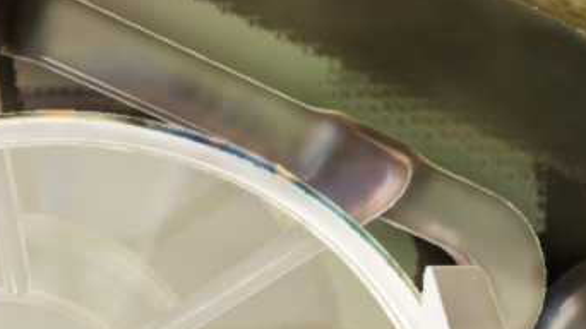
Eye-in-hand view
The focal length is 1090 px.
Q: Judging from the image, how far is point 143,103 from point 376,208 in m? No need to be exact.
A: 0.06 meters
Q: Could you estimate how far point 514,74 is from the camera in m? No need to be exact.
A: 0.31 meters
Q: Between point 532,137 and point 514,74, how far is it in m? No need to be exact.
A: 0.02 meters
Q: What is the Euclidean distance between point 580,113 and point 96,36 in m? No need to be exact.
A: 0.14 meters
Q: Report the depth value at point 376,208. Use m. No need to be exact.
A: 0.24 meters
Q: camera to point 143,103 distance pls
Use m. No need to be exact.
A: 0.26 meters
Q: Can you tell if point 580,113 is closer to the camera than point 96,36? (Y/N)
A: N
